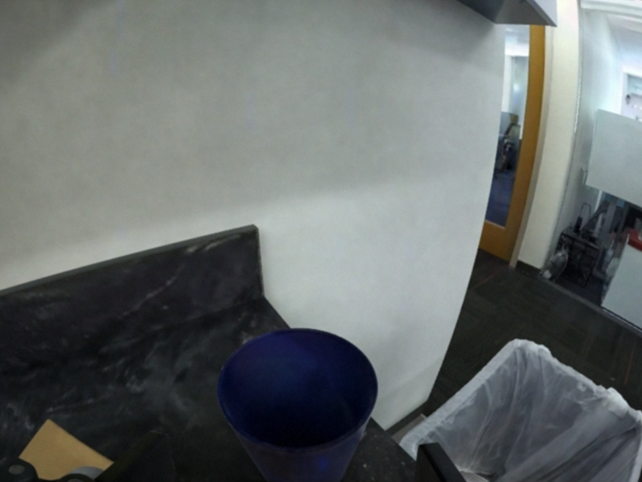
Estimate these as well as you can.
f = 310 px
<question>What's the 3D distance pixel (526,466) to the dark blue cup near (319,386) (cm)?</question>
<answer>About 65.3 cm</answer>
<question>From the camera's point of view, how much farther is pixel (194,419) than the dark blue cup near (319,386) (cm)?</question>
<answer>About 3.4 cm</answer>
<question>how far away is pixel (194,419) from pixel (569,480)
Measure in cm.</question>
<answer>About 75.7 cm</answer>
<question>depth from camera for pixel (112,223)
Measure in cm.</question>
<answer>About 27.7 cm</answer>
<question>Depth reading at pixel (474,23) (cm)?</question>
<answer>About 45.5 cm</answer>
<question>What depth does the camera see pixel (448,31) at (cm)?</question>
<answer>About 42.9 cm</answer>
